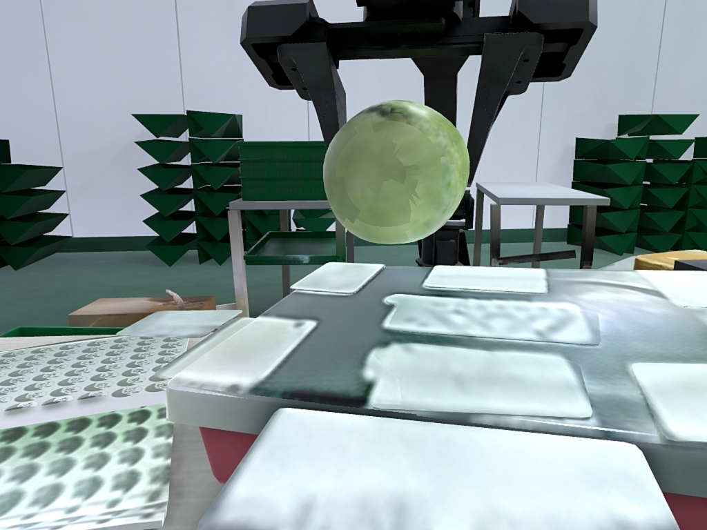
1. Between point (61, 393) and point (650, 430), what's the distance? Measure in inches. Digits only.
14.9
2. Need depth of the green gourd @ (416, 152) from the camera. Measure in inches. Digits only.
7.6
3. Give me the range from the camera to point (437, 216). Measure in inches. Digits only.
8.2
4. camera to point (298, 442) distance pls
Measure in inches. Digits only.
6.5
